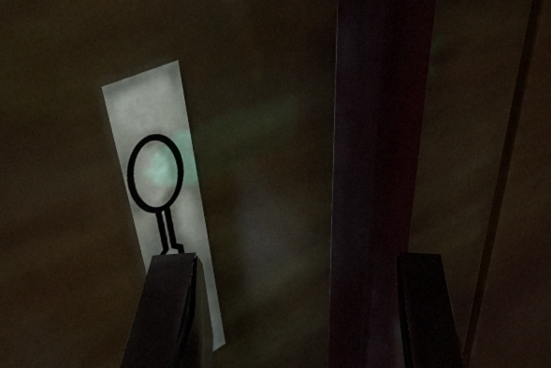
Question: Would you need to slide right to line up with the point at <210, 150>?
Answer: No.

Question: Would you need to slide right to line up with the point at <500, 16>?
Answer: Yes.

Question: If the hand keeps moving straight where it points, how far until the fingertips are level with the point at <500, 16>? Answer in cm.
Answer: 7.9 cm.

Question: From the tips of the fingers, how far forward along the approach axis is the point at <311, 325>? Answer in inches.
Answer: 1.7 in.

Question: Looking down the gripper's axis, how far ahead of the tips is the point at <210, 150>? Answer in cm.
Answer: 2.9 cm.

